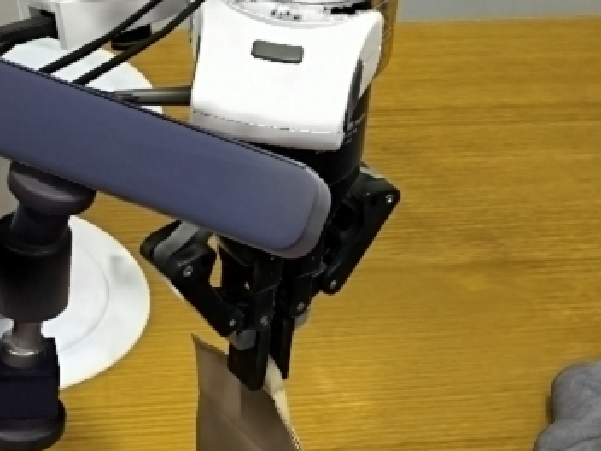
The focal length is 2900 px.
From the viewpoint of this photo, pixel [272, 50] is 1.18 meters away.
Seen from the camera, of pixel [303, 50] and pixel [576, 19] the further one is pixel [576, 19].
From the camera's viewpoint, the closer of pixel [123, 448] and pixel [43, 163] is pixel [43, 163].
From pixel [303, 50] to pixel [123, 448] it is 0.46 meters.
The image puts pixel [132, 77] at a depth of 1.89 meters.
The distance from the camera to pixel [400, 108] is 1.90 meters.
